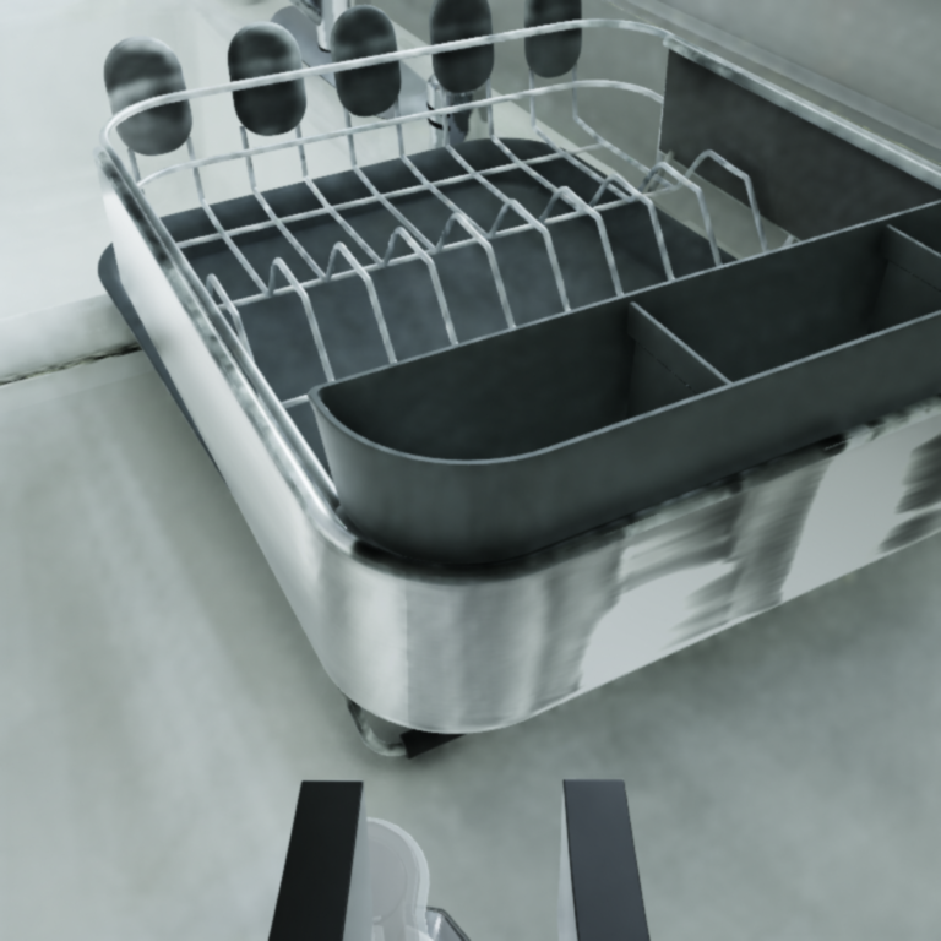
Robot, how far forward along the gripper's pointing direction is the dish rack at <478, 404> from your fingertips? Reply in plain English. Answer: Roughly 18.6cm.
Please report the left/right offset of the dish rack at <478, 404> from the gripper. Reply in plain English. Answer: From here, 0.3cm to the right.
I need to center on point <428, 411>. Shift left or right? Reply in plain English. Answer: That's left.
can u tell if point <509, 550> is left or right of gripper
Reply in plain English. Answer: Point <509, 550>? right.
